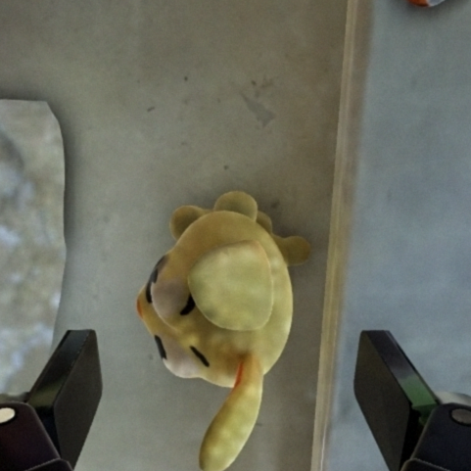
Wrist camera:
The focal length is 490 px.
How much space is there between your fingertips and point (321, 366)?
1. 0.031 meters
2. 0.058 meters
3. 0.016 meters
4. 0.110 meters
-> 2. 0.058 meters
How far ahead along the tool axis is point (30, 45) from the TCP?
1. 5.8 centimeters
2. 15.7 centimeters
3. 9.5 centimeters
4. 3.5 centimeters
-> 3. 9.5 centimeters
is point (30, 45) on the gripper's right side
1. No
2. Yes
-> 1. No
